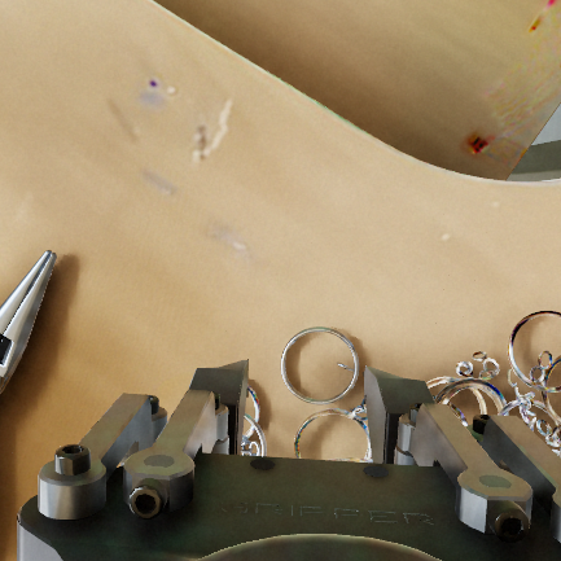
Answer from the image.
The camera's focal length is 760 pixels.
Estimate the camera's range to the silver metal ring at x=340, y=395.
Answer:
9.6 in, roughly.
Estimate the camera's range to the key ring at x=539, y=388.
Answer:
9.3 in, roughly.
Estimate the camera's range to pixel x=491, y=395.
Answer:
9.5 in, roughly.
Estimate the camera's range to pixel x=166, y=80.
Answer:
9.3 in, roughly.
